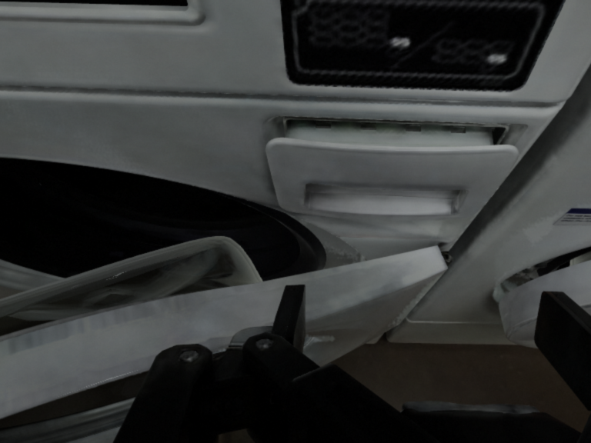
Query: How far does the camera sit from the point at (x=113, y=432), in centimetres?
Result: Close to 60.9 cm.
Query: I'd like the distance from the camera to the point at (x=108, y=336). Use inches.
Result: About 10.1 in.
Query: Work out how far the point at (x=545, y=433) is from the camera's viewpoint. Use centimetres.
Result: 8.4 cm or so.
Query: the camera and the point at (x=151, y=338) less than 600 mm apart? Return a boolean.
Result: true
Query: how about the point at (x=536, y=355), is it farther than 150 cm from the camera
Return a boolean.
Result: false
